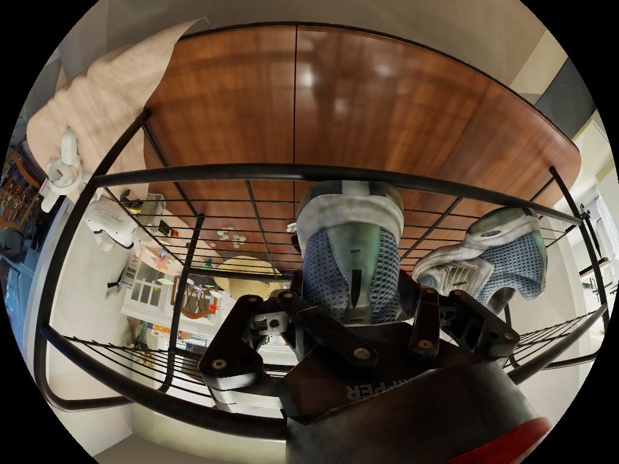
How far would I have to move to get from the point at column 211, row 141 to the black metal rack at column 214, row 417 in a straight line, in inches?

13.4 inches

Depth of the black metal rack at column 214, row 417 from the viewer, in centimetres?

7.4 centimetres

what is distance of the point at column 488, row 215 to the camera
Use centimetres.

17.9 centimetres

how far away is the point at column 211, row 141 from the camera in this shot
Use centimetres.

29.5 centimetres

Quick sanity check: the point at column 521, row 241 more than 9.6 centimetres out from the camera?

yep

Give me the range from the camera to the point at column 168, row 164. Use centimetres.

33.0 centimetres

